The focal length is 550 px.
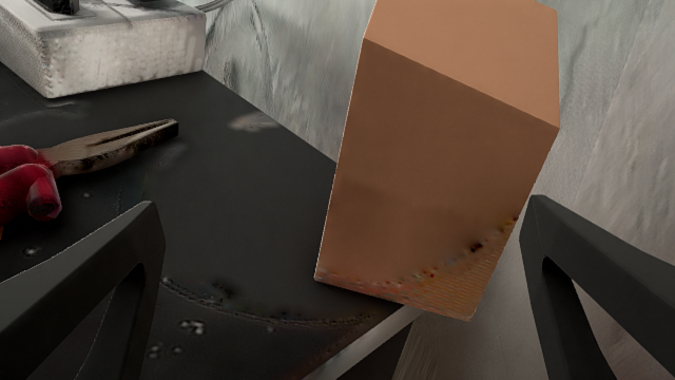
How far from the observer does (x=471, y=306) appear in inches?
8.71

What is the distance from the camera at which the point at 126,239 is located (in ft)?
0.358

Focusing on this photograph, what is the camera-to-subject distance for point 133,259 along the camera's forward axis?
113 mm

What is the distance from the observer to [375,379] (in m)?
0.297

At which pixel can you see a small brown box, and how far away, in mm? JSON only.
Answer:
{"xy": [411, 197], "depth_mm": 198}

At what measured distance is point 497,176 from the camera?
0.186m

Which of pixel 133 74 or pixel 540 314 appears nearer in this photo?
pixel 540 314

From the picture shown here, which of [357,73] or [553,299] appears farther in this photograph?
[357,73]

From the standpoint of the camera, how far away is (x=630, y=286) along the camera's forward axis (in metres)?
0.084

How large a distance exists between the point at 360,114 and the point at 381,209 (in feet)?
0.129

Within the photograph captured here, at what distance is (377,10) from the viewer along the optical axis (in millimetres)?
180

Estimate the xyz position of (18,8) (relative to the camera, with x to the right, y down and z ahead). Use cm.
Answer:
(-17.7, -10.0, 30.3)

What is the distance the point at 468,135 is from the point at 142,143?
173 mm

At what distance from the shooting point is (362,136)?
0.618 ft

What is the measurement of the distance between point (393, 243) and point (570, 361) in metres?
0.107

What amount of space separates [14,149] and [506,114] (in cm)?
20.8

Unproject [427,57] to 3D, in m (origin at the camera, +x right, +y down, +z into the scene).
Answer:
(0.029, -0.042, 0.173)

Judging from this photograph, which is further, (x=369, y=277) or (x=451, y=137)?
(x=369, y=277)

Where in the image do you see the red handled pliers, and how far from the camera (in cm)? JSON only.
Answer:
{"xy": [17, 179], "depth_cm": 22.5}
